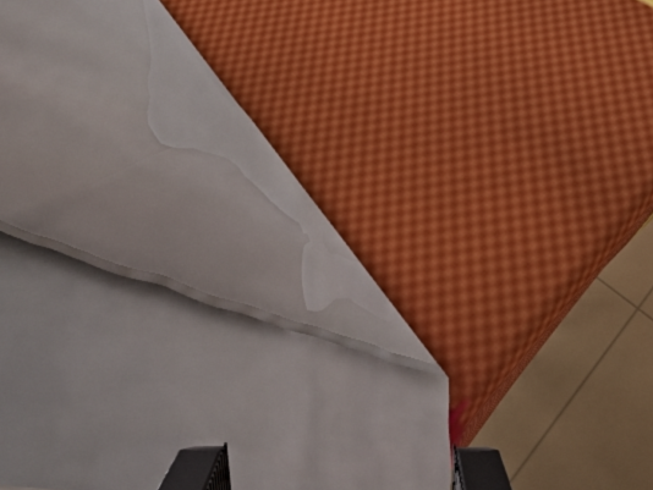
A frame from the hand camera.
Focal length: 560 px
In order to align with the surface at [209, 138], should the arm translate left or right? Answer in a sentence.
Relative to my fingers, the surface at [209, 138] is on my left.

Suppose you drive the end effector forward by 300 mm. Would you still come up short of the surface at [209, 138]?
Nope

